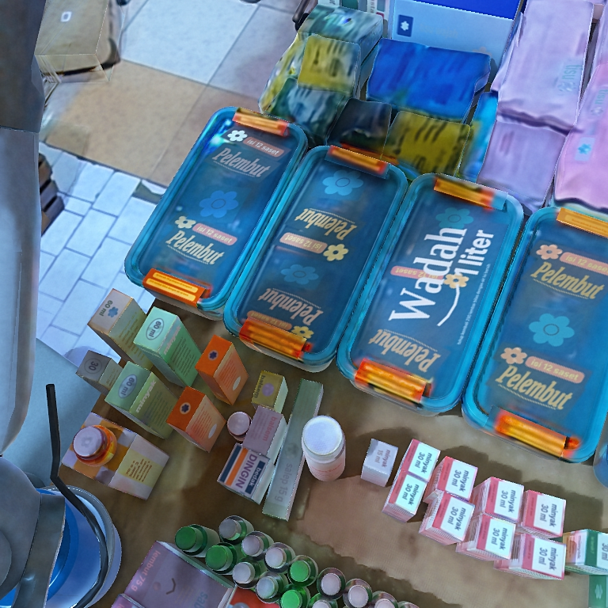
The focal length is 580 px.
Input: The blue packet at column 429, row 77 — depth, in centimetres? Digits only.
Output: 74.1
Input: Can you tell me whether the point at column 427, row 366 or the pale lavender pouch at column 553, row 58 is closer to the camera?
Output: point at column 427, row 366
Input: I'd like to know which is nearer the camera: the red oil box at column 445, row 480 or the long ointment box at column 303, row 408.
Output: red oil box
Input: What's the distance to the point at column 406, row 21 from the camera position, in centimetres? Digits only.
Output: 76.3
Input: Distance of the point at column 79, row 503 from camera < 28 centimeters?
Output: nope
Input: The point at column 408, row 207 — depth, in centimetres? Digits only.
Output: 64.3
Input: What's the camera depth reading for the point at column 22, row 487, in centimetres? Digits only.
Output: 36.5
